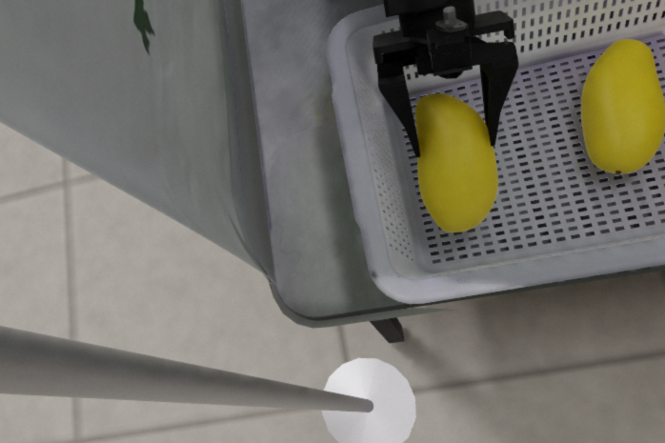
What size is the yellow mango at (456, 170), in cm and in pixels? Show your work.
Real span ~ 11.2 cm
Edge pixels: (454, 97), (459, 232)
Span in pixels = sqrt((459 - 454)**2 + (232 - 97)**2) = 135 px
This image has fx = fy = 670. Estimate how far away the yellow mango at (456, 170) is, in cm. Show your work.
Depth = focal length * real span / span in pixels = 670 * 11.2 / 135 = 55.6 cm
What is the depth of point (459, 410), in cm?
124.9
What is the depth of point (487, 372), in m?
1.255
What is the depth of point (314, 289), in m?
0.651
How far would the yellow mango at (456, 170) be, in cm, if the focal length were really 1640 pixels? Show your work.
Depth = focal length * real span / span in pixels = 1640 * 11.2 / 135 = 136.1 cm
